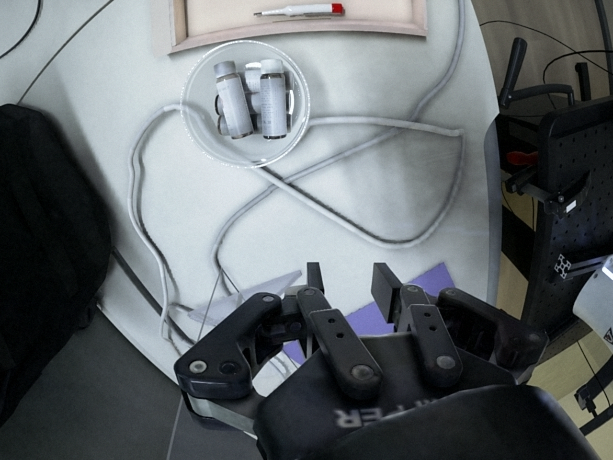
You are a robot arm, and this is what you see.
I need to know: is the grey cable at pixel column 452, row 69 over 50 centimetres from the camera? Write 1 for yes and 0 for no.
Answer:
0
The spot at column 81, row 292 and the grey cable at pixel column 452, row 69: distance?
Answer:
About 59.2 centimetres.
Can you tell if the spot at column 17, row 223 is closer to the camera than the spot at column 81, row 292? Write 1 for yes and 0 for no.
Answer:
1
